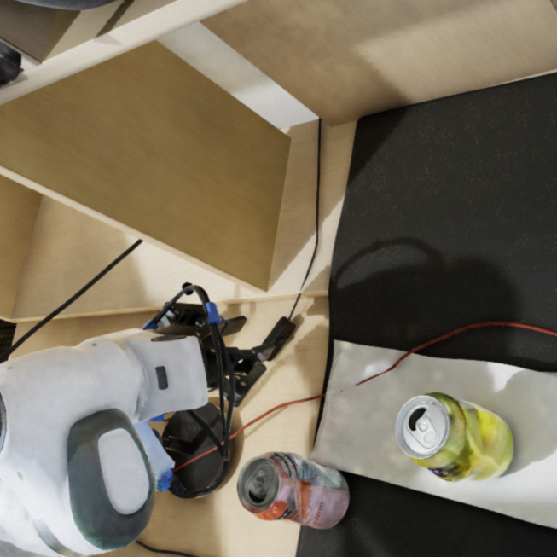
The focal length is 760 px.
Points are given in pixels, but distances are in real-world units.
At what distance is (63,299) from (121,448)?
0.682 meters

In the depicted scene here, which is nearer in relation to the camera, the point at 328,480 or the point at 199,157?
the point at 328,480

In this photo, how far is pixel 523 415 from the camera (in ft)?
2.336

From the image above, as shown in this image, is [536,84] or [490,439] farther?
[536,84]

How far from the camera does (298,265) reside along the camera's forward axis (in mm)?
947

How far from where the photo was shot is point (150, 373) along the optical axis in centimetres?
68.4

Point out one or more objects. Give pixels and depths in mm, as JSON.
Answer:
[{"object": "black cable", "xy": [90, 284], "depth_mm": 921}, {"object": "red cable", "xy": [409, 353], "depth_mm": 800}, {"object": "orange soda can", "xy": [269, 496], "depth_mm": 738}, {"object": "yellow soda can", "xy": [468, 441], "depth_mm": 641}]

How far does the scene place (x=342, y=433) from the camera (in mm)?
838

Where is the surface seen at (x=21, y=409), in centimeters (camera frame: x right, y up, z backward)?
(-19.7, -10.0, -58.9)

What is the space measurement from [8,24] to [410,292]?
0.497 metres

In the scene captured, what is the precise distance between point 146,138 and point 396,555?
1.672ft

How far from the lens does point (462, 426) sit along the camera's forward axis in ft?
2.094

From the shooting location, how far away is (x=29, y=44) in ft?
1.635

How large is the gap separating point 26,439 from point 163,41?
1.854ft

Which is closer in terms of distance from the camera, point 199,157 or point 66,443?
point 66,443

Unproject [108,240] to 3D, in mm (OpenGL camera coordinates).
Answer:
(-275, 62, -1233)

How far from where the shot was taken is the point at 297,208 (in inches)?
38.63

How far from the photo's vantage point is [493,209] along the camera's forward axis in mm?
785
